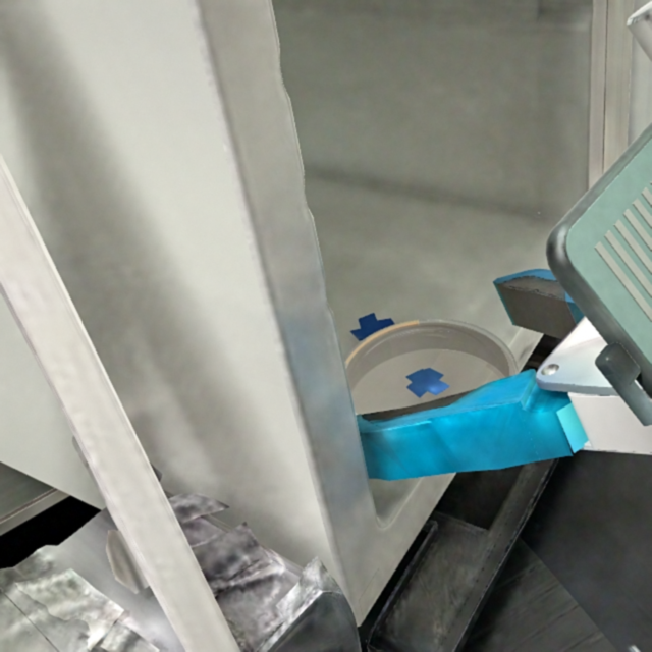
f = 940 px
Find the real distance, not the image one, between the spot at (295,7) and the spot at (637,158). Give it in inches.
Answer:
They're about 15.8 inches apart.
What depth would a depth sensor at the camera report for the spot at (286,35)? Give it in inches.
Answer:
Roughly 25.0 inches.
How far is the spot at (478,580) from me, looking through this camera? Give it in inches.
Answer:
Maybe 18.4 inches.
